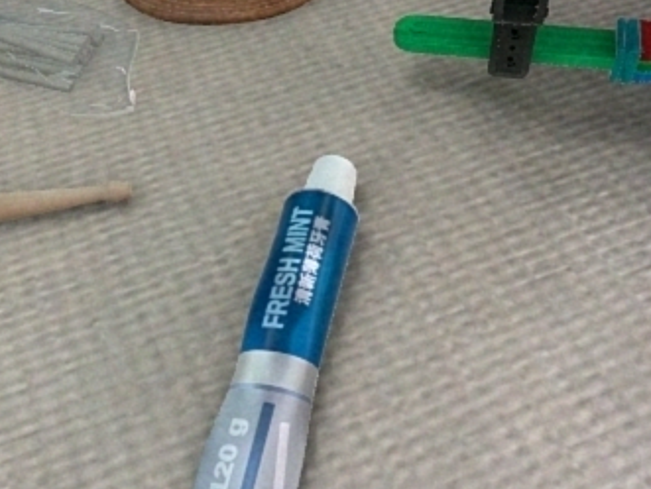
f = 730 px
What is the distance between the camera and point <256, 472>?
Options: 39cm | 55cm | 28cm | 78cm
28cm
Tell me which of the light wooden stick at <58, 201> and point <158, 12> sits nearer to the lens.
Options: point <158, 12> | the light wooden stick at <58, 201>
the light wooden stick at <58, 201>
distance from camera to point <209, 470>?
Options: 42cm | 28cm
28cm
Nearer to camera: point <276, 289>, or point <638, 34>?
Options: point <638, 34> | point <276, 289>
point <276, 289>
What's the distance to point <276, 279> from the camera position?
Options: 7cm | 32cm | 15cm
32cm
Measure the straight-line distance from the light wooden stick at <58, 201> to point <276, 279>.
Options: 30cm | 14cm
14cm
